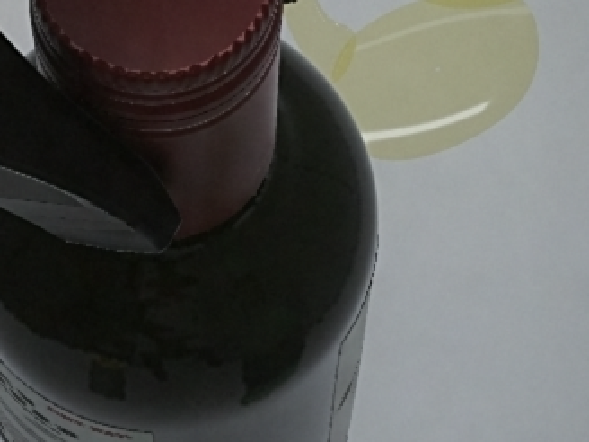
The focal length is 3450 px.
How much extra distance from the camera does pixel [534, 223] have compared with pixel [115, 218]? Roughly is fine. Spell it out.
twenty-seven centimetres
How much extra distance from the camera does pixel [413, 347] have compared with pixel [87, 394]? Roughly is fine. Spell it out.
twenty-one centimetres
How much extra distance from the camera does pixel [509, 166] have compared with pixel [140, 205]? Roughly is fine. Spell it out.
twenty-seven centimetres
